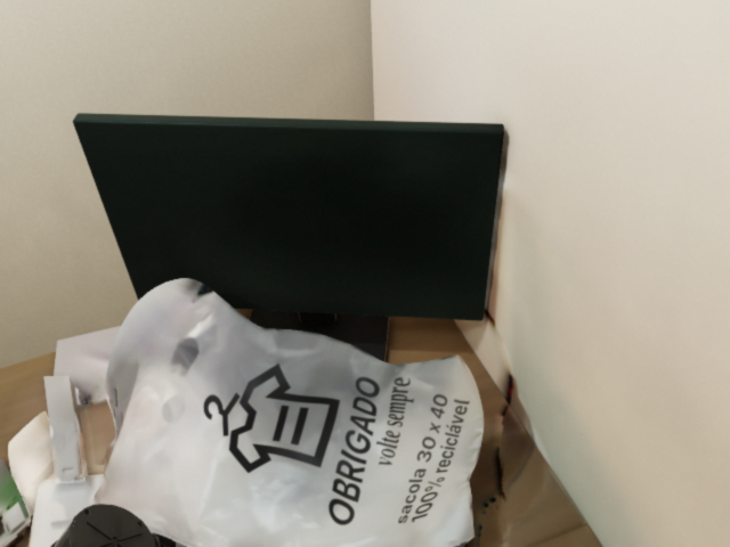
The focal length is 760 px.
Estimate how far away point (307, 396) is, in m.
0.76
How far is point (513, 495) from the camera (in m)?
0.85
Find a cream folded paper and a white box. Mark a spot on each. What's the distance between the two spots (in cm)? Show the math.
Cream folded paper: pixel (34, 448), depth ≈ 89.0 cm
White box: pixel (57, 400), depth ≈ 93.2 cm
Offset across the image ≈ 5.0 cm
Depth offset = 93.2 - 89.0 = 4.2 cm
Total distance = √(offset across the image² + depth offset²) = √(5.0² + 4.2²) = 6.5 cm
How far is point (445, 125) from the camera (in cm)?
73.3
